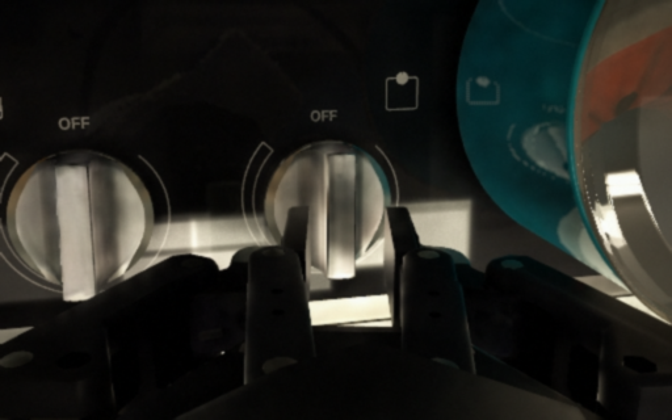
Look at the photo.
Question: Please report the distance between the lens and point 509,17. In mm, please.
Answer: Roughly 187 millimeters

Question: Depth estimate for point 7,290, please. In mm, please.
Answer: Roughly 212 millimeters

Question: Has point 499,368 got more than 90 millimeters of space between it and the camera? Write 1 for yes and 0 for no.
Answer: 1

Question: How far are point 7,290 and point 509,17 from each other in mm?
Answer: Roughly 166 millimeters

Question: Estimate the real-world distance between point 490,150 and point 499,368. In mm, please.
Answer: Roughly 89 millimeters

